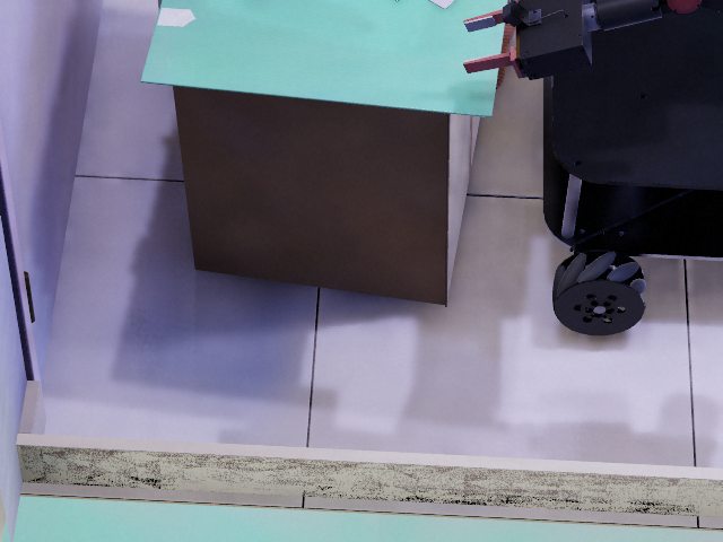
Find the distance between the spot at pixel 69,77 and the camera.
Answer:
Its depth is about 3.83m.
In this picture, how far from the camera is the spot at pixel 112,469?
Answer:
About 3.54m.
Depth to the spot at pixel 521,326, please.
Answer:
Somewhere near 3.79m.
how far away is the spot at pixel 521,326 from the spot at pixel 380,77
Answer:
~0.66m
distance from camera to the spot at pixel 380,77?
Answer:
Roughly 3.29m from the viewpoint.
Let me know the depth of the spot at pixel 250,378.
Answer:
That's 3.71m.
